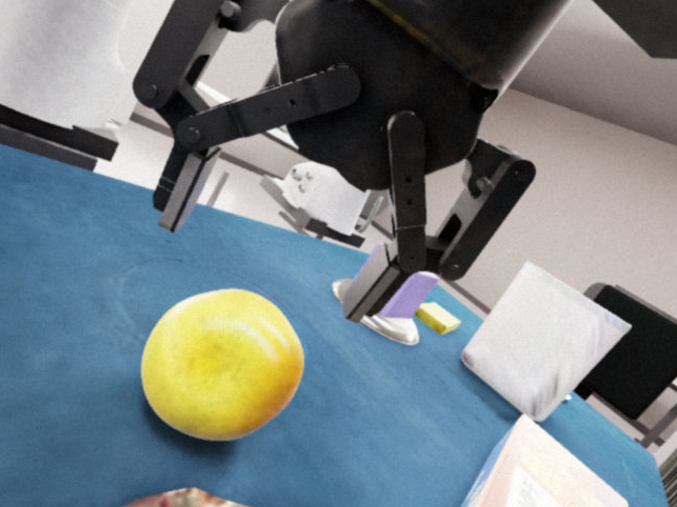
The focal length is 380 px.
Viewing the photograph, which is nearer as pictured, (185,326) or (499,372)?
(185,326)

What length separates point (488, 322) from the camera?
51.1 cm

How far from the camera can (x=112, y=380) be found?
199mm

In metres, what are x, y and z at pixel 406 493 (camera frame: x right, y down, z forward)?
(0.044, 0.155, 0.241)

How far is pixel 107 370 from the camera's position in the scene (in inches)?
7.99

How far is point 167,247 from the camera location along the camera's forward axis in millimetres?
356

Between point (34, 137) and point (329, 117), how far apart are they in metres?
0.43

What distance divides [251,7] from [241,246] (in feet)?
1.15

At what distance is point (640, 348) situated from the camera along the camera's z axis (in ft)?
5.01

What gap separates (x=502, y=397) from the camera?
1.628 feet

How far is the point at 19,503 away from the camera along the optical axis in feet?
0.45

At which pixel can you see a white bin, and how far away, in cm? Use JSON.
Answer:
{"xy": [516, 362], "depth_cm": 48.2}

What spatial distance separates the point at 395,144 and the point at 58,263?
0.799ft

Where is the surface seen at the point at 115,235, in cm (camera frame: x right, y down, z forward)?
(-18.8, -1.6, 32.6)

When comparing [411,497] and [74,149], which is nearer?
[411,497]

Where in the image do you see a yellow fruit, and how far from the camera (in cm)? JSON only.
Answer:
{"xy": [256, 365], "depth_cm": 16.8}

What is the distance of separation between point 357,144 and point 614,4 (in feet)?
0.27

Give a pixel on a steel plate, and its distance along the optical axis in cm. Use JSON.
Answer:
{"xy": [407, 333], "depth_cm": 47.5}

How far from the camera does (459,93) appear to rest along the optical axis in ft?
0.43

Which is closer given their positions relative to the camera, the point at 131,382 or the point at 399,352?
the point at 131,382
